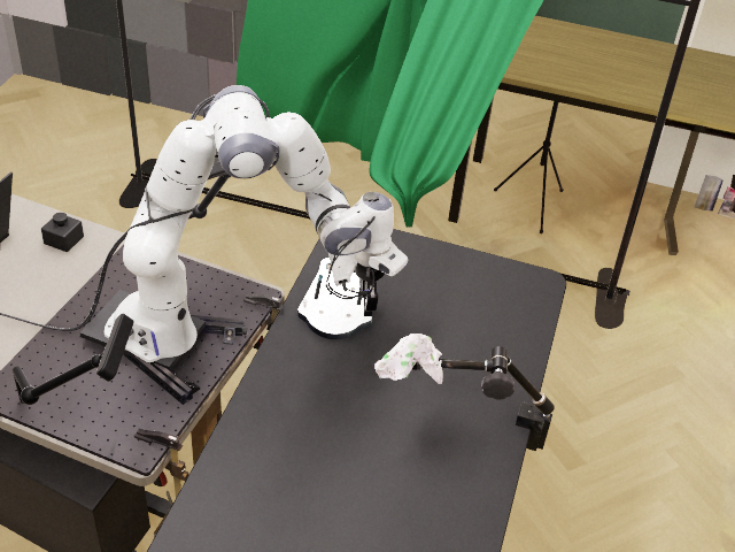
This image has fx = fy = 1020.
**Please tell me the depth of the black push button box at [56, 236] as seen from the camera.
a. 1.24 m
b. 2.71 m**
b. 2.71 m

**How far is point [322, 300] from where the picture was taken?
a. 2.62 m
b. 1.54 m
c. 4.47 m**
a. 2.62 m

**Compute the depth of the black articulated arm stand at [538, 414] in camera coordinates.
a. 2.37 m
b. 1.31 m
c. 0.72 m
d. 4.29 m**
a. 2.37 m

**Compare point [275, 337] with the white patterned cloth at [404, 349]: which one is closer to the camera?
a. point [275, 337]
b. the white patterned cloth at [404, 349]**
b. the white patterned cloth at [404, 349]

